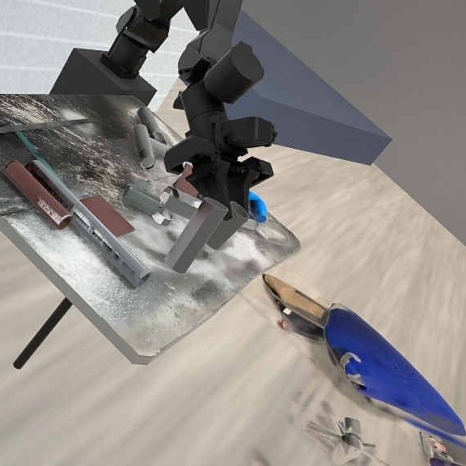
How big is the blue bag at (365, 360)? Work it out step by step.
True size ≈ 34.5 cm
Opposite edges: (326, 322), (436, 427)
Size in pixels = √((436 - 326)² + (427 - 322)²) = 152 px
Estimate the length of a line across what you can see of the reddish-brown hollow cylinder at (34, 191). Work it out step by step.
True size ≈ 10.3 cm
Opposite edges: (6, 163), (67, 225)
Size in pixels = √((67 - 6)² + (225 - 163)²) = 87 px
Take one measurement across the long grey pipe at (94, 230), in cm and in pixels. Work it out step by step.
True size ≈ 20.4 cm
Opposite edges: (27, 163), (145, 281)
Size in pixels = √((145 - 27)² + (281 - 163)²) = 167 px
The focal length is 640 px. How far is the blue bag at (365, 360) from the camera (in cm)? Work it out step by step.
Distance from the camera = focal length × true size / size in pixels = 640 × 34.5 / 152 = 145.3 cm
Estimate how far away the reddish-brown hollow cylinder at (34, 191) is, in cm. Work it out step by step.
Distance from the camera = focal length × true size / size in pixels = 640 × 10.3 / 87 = 75.8 cm
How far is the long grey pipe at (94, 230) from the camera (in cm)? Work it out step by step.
Distance from the camera = focal length × true size / size in pixels = 640 × 20.4 / 167 = 78.2 cm
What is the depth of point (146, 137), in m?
1.05
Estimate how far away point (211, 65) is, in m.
0.89
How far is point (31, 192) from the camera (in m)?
0.74
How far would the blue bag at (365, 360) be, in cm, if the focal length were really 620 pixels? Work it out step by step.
Distance from the camera = focal length × true size / size in pixels = 620 × 34.5 / 152 = 140.7 cm
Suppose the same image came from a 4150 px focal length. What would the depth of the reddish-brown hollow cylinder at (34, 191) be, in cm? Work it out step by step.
Distance from the camera = focal length × true size / size in pixels = 4150 × 10.3 / 87 = 491.3 cm
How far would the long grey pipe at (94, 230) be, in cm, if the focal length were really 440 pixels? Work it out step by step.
Distance from the camera = focal length × true size / size in pixels = 440 × 20.4 / 167 = 53.7 cm
